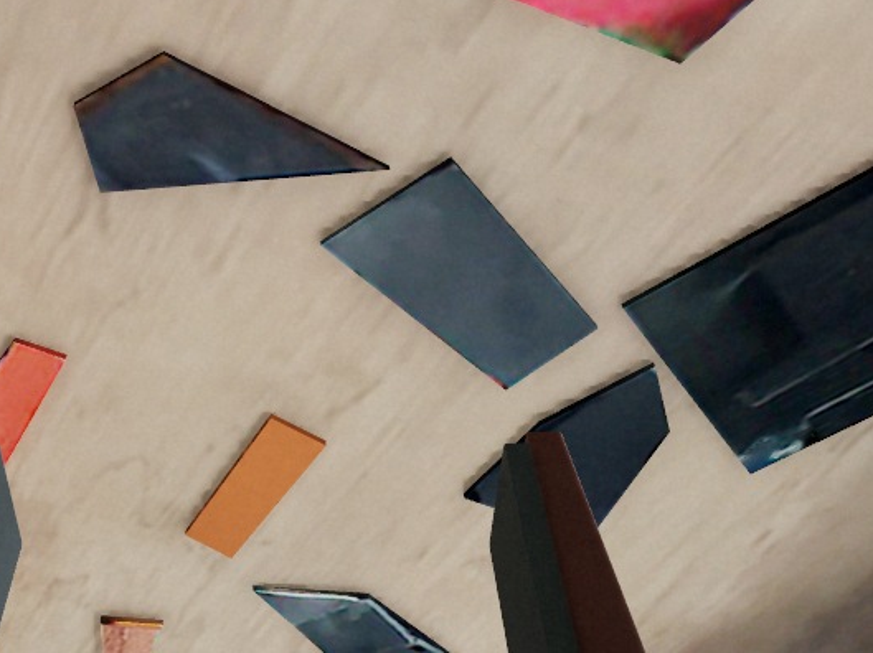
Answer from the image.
the grey scrap at pixel [405, 254] forward offset from the jaw tips along the approach axis	9.9 cm
measured fingertip distance to the dark pointed shard at pixel [124, 126]	10.4 cm
fingertips → the red strip at pixel [18, 389]	14.0 cm
